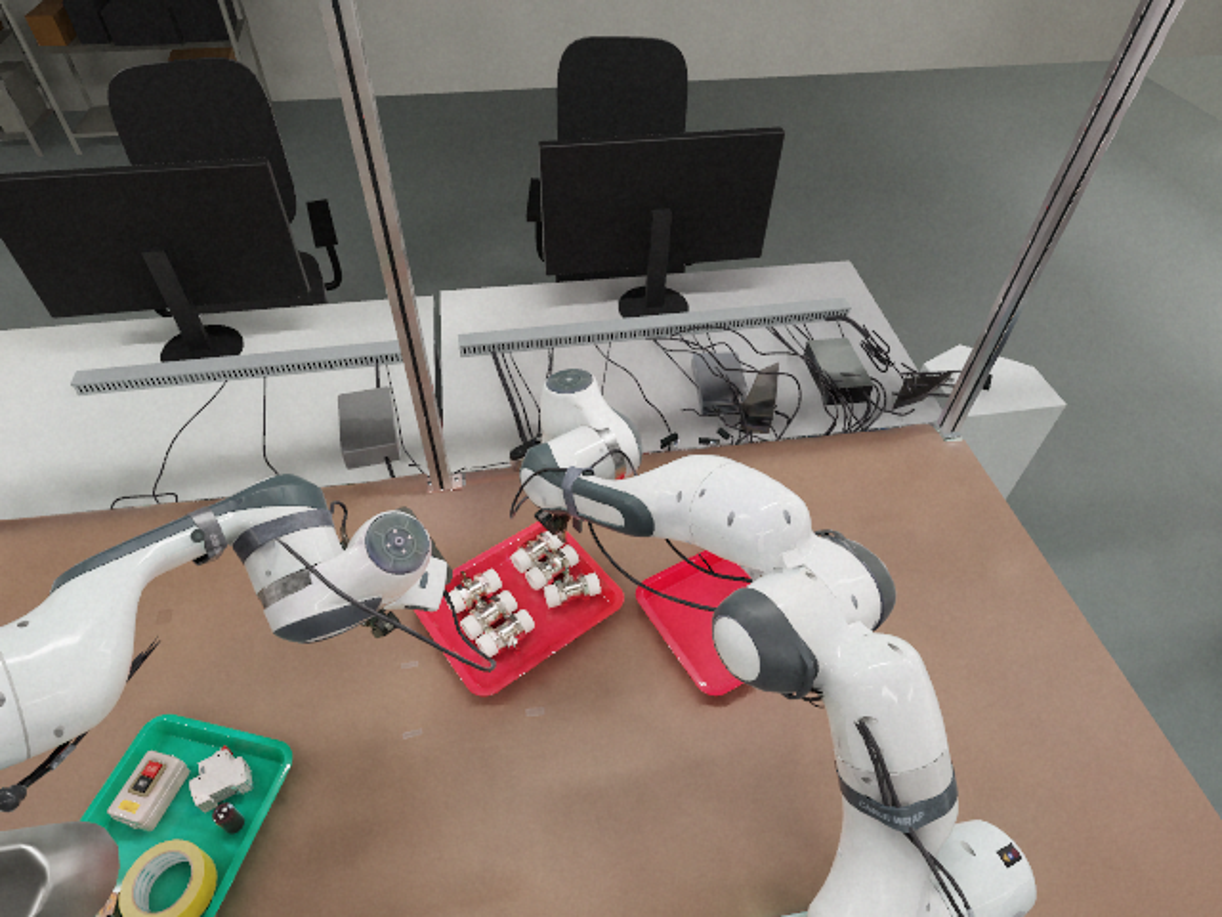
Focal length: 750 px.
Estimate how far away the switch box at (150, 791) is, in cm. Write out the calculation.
Physical size: about 7.2 cm
Endpoints: (129, 777), (169, 804)
Size in pixels = sqrt((169 - 129)^2 + (804 - 777)^2) = 48 px
Distance = focal length * physical size / size in pixels = 750 * 7.2 / 48 = 112.5 cm
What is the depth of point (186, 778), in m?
1.193
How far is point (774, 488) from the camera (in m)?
0.805
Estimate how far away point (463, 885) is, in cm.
110.4
